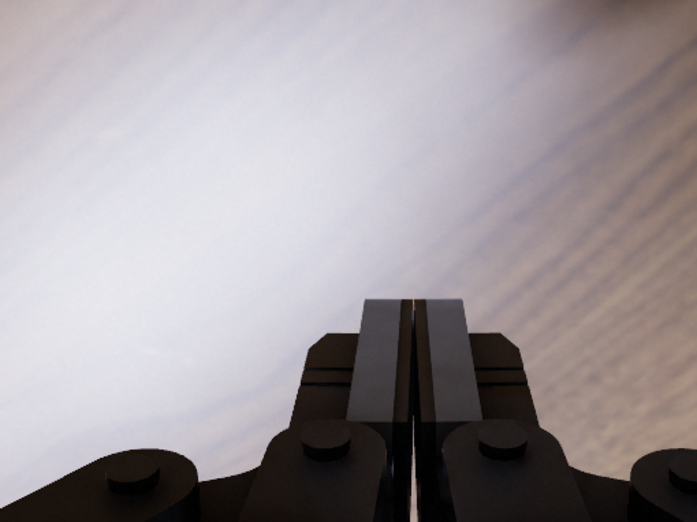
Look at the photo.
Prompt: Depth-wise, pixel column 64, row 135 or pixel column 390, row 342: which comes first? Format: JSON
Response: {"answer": "pixel column 390, row 342"}

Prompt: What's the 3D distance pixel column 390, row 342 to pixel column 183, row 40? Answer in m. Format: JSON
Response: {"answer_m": 0.106}

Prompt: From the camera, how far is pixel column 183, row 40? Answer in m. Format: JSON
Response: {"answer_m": 0.216}

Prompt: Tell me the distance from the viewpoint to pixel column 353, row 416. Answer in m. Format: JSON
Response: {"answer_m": 0.117}

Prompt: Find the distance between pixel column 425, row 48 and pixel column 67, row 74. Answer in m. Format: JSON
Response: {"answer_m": 0.074}

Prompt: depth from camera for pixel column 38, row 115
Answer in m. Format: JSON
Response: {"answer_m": 0.227}

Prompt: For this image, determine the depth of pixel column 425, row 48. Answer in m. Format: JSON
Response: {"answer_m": 0.211}

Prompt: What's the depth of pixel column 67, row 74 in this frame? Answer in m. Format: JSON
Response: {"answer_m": 0.222}

